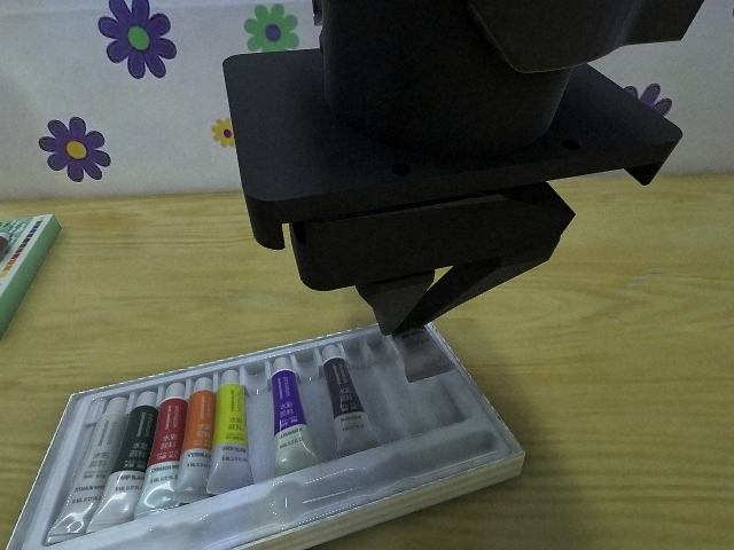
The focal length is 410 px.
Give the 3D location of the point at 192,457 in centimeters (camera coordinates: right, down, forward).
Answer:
(-7.0, 7.3, 16.4)

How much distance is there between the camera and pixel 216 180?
0.47 meters

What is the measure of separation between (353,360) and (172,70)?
36.8 centimetres

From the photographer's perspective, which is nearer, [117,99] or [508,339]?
[508,339]

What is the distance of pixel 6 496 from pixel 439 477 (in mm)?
178

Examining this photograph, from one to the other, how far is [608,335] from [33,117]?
0.56 metres

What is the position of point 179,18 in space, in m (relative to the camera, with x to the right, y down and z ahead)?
(-0.178, -0.244, 0.392)

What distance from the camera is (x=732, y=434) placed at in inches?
6.98

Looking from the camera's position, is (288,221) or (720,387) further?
(720,387)

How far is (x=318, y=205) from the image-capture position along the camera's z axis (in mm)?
78

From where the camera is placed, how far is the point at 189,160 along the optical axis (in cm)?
45.6

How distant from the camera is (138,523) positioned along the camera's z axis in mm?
145

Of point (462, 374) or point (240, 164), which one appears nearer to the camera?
point (240, 164)

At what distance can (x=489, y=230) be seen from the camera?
0.332 feet

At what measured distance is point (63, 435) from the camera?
18.1 cm

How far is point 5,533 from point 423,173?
0.675 ft

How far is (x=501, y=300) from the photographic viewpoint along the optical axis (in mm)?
267
